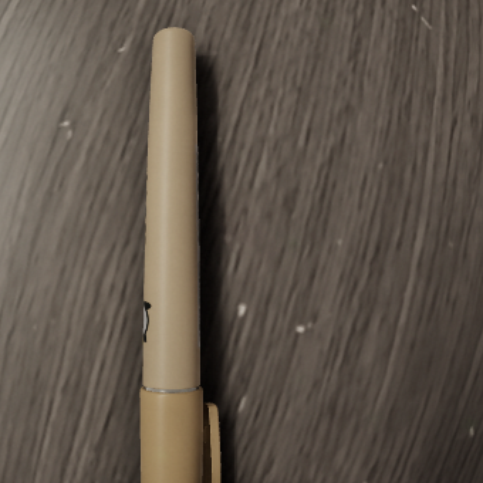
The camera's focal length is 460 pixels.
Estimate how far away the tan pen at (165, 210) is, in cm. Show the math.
Actual size ~ 1.1 cm
Edge pixels: (146, 210), (198, 210)
Size in pixels = 198 - 146 = 52 px
Depth = focal length * actual size / size in pixels = 460 * 1.1 / 52 = 9.7 cm
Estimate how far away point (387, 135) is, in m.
0.104
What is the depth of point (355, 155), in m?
0.103
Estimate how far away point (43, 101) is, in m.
0.103
